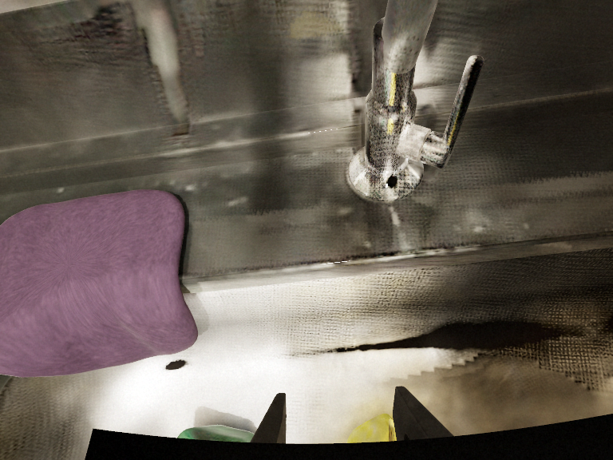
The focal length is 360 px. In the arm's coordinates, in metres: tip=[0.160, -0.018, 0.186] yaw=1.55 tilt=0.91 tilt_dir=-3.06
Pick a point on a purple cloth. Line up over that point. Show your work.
Purple cloth: pixel (76, 257)
Where the gripper would land: (352, 424)
Error right in the picture ~ -0.168 m
Error up in the picture ~ 0.092 m
Picture right, in the arm's axes = (cos(yaw), sin(yaw)) = (cos(1.55), sin(1.55)) = (0.021, 1.000)
Picture up, in the arm's axes = (-sin(yaw), cos(yaw)) = (-1.000, 0.021)
Move = error right * picture right + error up * picture up = -0.168 * (0.021, 1.000) + 0.092 * (-1.000, 0.021) = (-0.096, -0.166) m
Goal = tip + move = (0.160, -0.018) + (-0.096, -0.166) = (0.064, -0.184) m
Length of the move = sqrt((-0.096)**2 + (-0.166)**2) = 0.192 m
Lined up before the move (within 0.02 m)? 0.192 >= 0.02, so no
